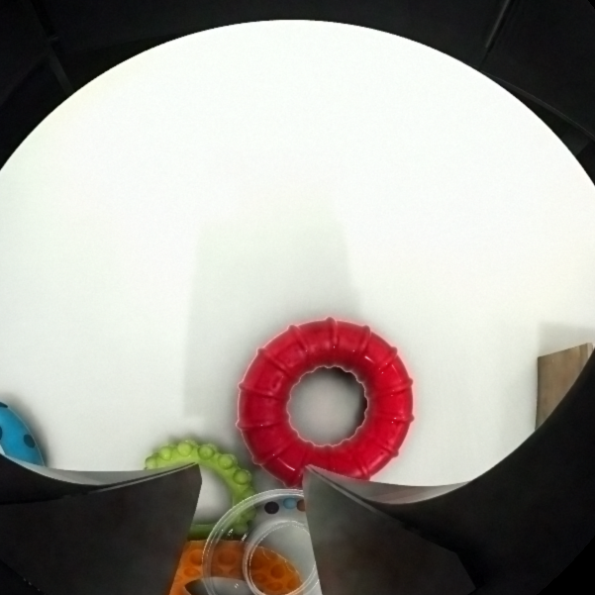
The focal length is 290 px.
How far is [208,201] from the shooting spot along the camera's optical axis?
0.624 feet

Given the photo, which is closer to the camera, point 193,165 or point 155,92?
point 193,165

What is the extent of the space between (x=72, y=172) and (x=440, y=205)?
1.071 ft

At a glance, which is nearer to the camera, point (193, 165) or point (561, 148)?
point (193, 165)

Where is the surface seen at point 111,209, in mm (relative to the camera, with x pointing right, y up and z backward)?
(-142, 66, -182)

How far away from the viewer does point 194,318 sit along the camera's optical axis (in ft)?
0.541

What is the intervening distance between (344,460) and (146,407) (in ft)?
0.372

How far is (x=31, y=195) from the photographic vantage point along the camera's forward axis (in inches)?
7.07

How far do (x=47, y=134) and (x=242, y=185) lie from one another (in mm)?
272

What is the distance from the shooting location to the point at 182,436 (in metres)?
0.143

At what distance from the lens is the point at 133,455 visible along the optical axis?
13.5 cm

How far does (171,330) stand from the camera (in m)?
0.161

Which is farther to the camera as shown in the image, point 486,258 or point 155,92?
point 155,92

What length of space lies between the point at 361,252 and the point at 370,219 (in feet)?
0.095

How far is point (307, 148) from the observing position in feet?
0.701

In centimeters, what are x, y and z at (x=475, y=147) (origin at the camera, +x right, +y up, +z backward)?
(19.8, 15.5, -24.2)

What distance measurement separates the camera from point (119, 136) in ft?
0.677
